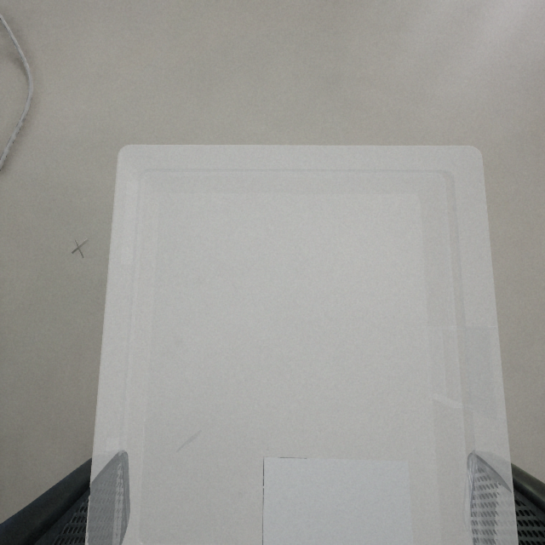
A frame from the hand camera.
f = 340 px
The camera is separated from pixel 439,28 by 0.188 m.
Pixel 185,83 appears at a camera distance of 0.180 m.
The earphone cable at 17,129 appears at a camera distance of 0.172 m.
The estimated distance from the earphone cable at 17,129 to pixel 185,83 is 0.088 m.
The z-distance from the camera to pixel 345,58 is 0.184 m.
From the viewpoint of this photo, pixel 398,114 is 0.179 m away.
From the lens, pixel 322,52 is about 0.185 m away.
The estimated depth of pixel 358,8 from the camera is 0.190 m.
